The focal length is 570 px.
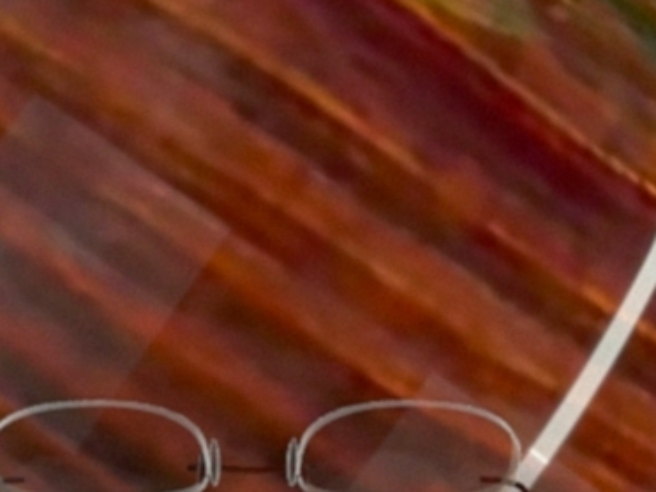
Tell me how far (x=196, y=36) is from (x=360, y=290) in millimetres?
71

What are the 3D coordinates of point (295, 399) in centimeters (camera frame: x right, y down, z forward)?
(-0.7, 3.4, 12.4)

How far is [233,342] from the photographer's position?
12.3 centimetres

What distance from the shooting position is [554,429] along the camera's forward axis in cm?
13.2

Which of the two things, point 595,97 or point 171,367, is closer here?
point 171,367

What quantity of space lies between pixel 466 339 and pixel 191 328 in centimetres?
6.4

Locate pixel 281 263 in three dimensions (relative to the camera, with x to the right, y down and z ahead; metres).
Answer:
(-0.010, 0.004, 0.126)

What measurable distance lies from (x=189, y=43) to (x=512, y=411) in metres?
0.118

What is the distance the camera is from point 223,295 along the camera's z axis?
124 mm

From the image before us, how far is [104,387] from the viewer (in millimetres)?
118

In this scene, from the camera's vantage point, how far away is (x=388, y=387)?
0.417 feet

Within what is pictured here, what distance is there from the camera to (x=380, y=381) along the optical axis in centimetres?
12.7

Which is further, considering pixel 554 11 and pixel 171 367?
pixel 554 11

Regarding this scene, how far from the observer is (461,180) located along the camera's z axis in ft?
0.438

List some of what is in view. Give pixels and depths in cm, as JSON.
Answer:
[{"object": "glasses", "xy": [342, 468], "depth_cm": 11.7}]

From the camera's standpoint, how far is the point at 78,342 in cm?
11.8

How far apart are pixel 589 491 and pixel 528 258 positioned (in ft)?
0.214
